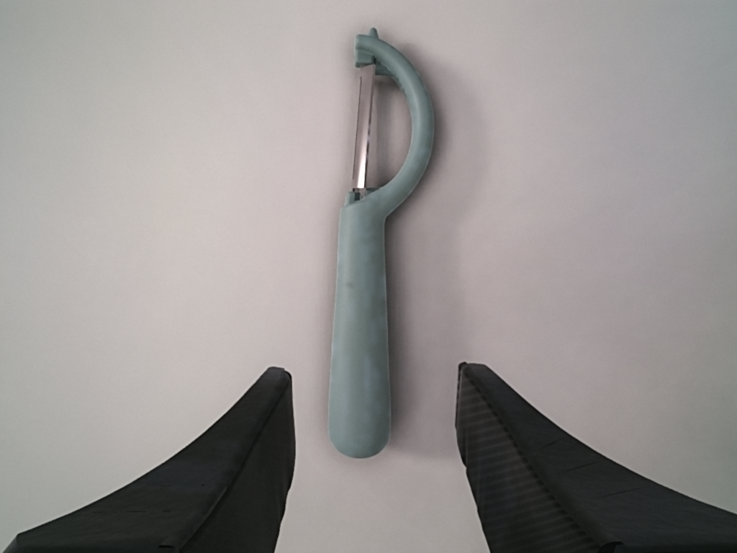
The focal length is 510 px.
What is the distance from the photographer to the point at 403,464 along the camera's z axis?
21.0 cm

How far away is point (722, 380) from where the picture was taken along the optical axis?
20.4 centimetres

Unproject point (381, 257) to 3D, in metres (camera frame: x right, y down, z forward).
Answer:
(0.005, -0.007, 0.193)

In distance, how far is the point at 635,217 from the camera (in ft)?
0.67

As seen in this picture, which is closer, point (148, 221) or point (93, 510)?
point (93, 510)

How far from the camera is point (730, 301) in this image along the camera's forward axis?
20.4 cm

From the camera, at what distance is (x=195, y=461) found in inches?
3.15

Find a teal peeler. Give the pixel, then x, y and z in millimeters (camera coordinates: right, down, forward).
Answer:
[362, 218], at (-2, -22, 190)

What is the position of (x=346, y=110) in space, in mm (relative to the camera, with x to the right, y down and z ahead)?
(-9, -68, 208)

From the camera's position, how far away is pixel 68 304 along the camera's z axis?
214 millimetres

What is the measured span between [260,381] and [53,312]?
0.15 meters

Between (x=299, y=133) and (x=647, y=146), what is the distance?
0.14m

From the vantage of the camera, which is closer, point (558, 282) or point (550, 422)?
point (550, 422)

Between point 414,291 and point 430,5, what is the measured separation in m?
0.12

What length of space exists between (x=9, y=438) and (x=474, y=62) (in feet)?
0.82

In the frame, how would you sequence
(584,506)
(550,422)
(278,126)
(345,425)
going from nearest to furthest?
(584,506), (550,422), (345,425), (278,126)

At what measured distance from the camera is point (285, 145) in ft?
0.69

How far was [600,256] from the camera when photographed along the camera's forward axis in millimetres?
205
